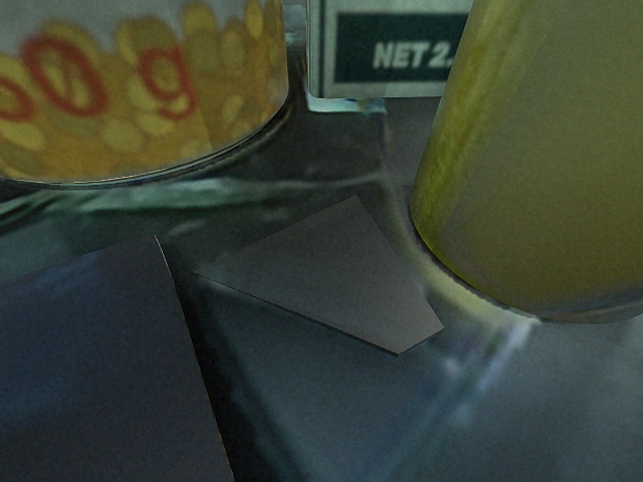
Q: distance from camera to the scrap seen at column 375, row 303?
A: 7 cm
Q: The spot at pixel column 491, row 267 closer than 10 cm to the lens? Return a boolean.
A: true
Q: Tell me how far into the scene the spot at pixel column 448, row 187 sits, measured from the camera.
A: 6 cm
